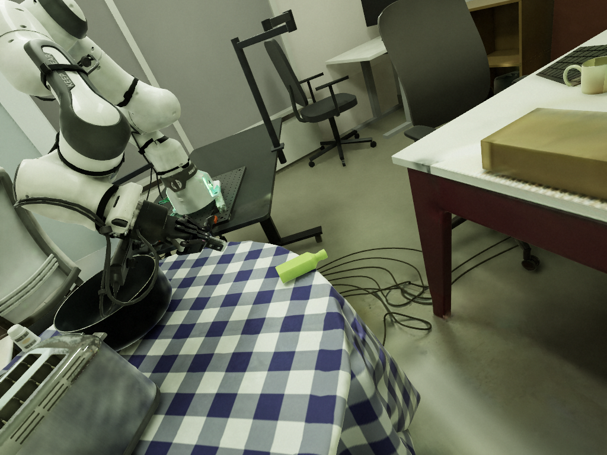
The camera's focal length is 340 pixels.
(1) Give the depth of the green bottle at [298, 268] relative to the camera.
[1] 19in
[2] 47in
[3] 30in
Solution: 3
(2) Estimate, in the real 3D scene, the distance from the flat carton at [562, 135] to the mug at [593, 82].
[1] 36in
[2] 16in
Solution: 2
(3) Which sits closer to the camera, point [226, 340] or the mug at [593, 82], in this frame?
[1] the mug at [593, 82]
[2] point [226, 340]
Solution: 2
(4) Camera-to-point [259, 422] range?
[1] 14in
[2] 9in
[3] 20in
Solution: 3
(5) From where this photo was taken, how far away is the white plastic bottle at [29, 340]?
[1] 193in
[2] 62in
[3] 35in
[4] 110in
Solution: 3
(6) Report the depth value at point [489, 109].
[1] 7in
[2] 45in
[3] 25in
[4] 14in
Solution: 2
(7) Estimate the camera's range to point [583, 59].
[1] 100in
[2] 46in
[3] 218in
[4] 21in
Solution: 2
